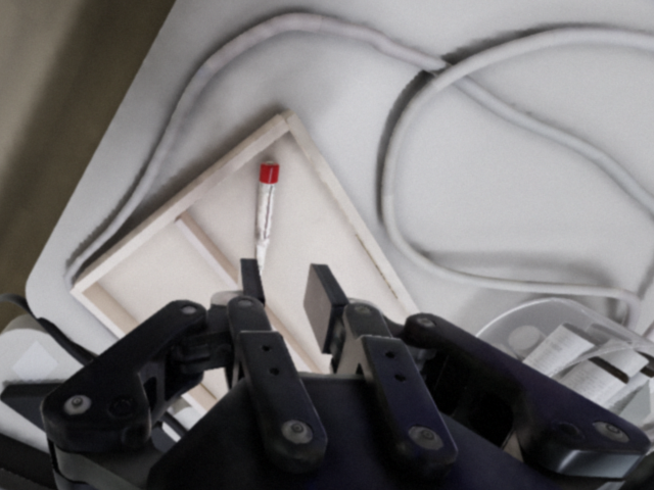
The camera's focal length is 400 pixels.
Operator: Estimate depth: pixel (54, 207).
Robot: 856 mm
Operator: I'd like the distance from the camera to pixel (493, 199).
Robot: 308 mm
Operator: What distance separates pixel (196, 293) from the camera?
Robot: 275 mm
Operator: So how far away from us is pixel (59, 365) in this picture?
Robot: 267 mm
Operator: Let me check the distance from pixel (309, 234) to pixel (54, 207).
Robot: 888 mm
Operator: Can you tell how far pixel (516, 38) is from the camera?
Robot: 273 mm
